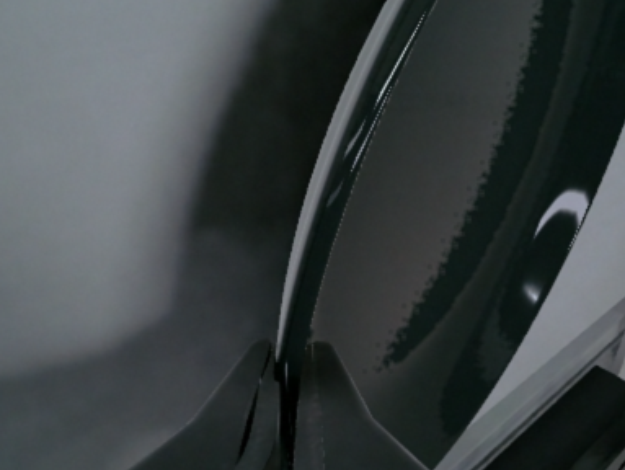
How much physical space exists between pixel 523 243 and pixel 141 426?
12.3cm

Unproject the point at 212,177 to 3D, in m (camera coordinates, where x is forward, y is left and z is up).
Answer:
(0.145, 0.016, 0.009)

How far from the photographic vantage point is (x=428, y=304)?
0.691 ft

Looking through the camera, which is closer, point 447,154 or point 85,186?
point 85,186

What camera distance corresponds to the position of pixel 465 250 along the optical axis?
219 mm

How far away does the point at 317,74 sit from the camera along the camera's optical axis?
0.15 metres

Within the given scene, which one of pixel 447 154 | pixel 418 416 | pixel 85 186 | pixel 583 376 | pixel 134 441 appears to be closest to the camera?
pixel 85 186

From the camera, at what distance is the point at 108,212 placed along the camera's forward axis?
5.15 inches

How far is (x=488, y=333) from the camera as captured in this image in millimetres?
238

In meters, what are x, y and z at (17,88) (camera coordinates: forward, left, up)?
(0.111, 0.035, 0.017)

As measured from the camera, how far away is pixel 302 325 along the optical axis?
0.393 feet

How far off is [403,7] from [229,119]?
1.58 inches

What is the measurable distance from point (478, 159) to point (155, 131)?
3.52 inches

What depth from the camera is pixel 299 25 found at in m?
0.14

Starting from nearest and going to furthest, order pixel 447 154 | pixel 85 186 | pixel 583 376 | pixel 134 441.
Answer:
1. pixel 85 186
2. pixel 134 441
3. pixel 447 154
4. pixel 583 376

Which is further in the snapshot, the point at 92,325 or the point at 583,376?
the point at 583,376

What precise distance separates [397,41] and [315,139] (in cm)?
5.2

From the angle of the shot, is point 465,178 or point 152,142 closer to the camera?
point 152,142

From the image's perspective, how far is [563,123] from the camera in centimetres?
23.4

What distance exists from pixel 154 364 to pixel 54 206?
0.134 ft

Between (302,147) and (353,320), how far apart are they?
36 millimetres

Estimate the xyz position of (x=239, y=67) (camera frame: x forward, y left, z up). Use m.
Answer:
(0.139, 0.011, 0.025)

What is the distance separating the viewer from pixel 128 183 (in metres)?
0.13
